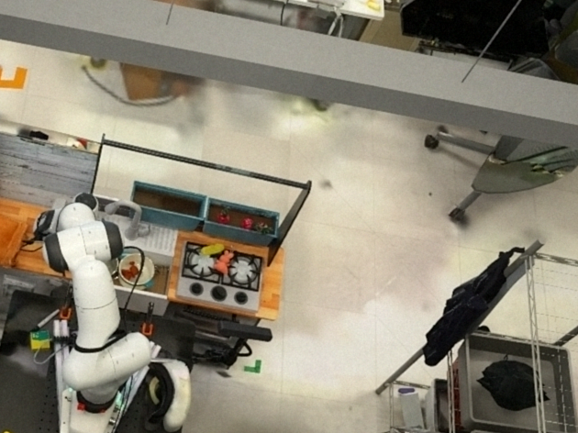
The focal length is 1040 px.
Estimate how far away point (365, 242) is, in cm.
457.9
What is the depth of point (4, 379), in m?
3.175
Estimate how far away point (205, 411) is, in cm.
402.4
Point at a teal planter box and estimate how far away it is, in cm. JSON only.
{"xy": [166, 205], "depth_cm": 363.4}
